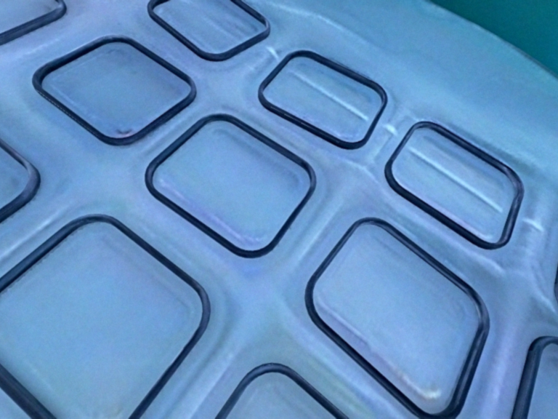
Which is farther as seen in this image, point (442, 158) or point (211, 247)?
point (442, 158)

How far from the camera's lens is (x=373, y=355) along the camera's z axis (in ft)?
0.205

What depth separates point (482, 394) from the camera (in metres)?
0.062

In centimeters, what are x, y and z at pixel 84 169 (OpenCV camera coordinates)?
(-5.5, -1.1, 7.3)

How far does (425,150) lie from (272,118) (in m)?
0.056

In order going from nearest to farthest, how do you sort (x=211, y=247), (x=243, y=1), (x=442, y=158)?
(x=211, y=247)
(x=442, y=158)
(x=243, y=1)

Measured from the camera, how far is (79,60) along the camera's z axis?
3.54 inches

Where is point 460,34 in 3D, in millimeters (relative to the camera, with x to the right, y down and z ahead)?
(67, -65, 96)

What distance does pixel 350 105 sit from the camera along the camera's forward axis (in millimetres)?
97

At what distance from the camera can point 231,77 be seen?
9.6 cm

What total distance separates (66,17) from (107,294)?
0.107 metres

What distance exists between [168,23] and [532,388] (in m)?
0.162

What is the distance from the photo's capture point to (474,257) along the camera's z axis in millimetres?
77

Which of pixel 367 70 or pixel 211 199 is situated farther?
pixel 367 70

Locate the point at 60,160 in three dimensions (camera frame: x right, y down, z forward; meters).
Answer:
(-0.062, -0.014, 0.074)

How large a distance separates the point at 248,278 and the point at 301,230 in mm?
20

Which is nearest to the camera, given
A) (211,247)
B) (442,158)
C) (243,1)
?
(211,247)

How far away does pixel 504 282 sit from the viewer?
75mm

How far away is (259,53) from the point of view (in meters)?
0.103

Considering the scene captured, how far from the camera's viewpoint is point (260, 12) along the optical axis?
0.375 ft

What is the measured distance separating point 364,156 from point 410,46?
53 mm
